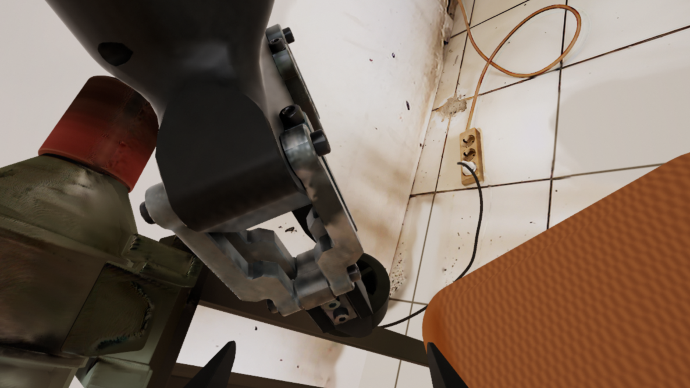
Estimate the real-world distance between the spot at (171, 93) and the spot at (101, 17). -> Somewhere around 1.7 cm.
With the spot at (601, 326) as zero, what's the depth of the tan power strip seen at (472, 136)? -> Roughly 77.1 cm.
The orange-brown cable seen at (561, 56) — depth? -> I'd estimate 88.1 cm.
Which is closer to the camera if you compare the black power cord seen at (473, 251) and the spot at (602, 315)? -> Should be the spot at (602, 315).
